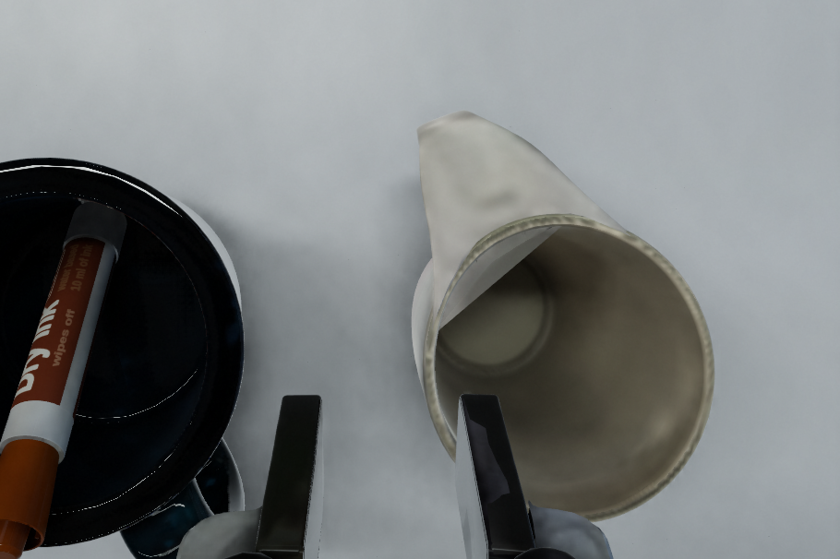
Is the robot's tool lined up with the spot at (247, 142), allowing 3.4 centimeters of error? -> No.
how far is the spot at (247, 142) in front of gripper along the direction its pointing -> 17.4 centimeters in the pointing direction.
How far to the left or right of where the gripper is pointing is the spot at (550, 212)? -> My estimate is 4.7 centimeters to the right.
